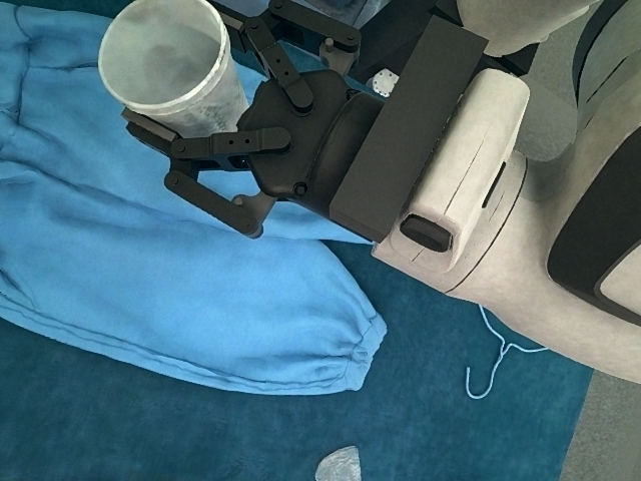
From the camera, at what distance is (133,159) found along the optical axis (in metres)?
0.38

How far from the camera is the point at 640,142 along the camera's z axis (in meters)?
0.13

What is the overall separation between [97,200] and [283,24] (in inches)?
9.99

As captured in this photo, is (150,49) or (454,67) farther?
(150,49)

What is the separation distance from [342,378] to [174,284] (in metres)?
0.23

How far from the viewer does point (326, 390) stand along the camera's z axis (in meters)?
0.48

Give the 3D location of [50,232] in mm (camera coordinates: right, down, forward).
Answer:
(-249, -7, 370)

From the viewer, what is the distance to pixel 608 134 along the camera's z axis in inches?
5.64

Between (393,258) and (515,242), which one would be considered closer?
(515,242)

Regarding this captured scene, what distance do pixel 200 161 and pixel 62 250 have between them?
0.23 m

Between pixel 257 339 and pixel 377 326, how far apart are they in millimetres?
147

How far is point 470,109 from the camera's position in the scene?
148mm

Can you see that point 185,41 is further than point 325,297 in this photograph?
No

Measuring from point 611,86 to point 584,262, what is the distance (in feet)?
0.23

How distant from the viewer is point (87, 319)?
39.3cm

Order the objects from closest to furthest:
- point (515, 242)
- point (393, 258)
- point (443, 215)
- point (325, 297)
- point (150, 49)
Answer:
1. point (443, 215)
2. point (515, 242)
3. point (393, 258)
4. point (150, 49)
5. point (325, 297)

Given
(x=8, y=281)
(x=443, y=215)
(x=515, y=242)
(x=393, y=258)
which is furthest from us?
(x=8, y=281)

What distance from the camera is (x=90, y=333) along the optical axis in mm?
395

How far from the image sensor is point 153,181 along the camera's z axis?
1.265 ft

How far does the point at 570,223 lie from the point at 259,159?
0.15 metres

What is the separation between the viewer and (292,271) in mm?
472

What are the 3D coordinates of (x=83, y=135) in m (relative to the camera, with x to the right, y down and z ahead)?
(-0.216, -0.095, 0.365)

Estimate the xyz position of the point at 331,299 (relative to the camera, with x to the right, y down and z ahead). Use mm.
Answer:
(13, 72, 494)
